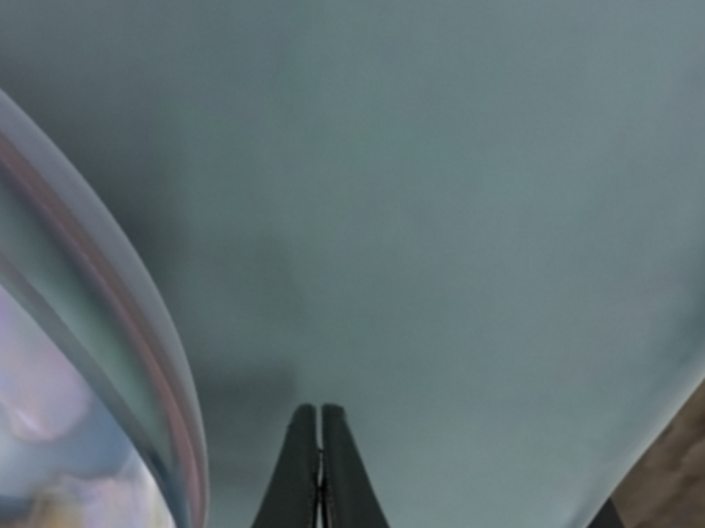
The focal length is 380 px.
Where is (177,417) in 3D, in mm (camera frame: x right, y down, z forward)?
(-54, 44, 113)

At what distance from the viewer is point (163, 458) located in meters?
0.065

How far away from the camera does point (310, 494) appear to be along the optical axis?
0.227 feet

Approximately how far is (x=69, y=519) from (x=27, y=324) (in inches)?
4.03

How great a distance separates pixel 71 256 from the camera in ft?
0.187

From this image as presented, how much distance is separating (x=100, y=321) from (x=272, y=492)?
0.040 metres

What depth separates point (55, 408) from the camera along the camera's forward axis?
11.2 centimetres

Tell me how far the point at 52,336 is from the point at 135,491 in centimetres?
10.7

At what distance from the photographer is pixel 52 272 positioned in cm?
4.8

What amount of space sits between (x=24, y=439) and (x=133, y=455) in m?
0.044

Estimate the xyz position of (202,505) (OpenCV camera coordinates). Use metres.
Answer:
(-0.038, 0.056, 0.095)

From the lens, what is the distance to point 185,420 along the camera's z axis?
78mm

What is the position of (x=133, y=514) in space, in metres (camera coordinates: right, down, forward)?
(-0.074, 0.080, 0.126)

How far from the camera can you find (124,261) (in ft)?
0.214

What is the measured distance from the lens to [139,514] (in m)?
0.123

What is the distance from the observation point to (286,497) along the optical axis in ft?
0.221
